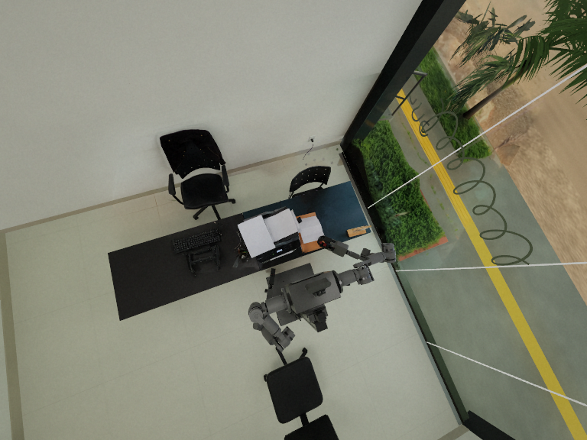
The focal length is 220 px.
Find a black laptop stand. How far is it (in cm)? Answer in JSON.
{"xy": [189, 257], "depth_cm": 200.9}
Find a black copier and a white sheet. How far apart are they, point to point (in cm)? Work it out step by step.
Black copier: at (287, 242), depth ~ 191.2 cm
White sheet: at (285, 221), depth ~ 189.9 cm
Gap in the image plane ~ 18.5 cm
Depth gap = 191.2 - 189.9 = 1.3 cm
Total distance = sqrt(gap in the image plane**2 + depth gap**2) = sqrt(18.5**2 + 1.3**2) = 18.5 cm
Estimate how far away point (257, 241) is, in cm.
182.7
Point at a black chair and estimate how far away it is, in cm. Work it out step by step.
Location: (299, 179)
Edges: (290, 185), (330, 174)
Span in the image = sqrt((330 - 290)**2 + (185 - 174)**2) = 41 px
Actual span ~ 46.9 cm
Distance = focal length * actual span / span in the image = 220 * 46.9 / 41 = 251.7 cm
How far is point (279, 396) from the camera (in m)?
2.067
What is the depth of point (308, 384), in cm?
212.2
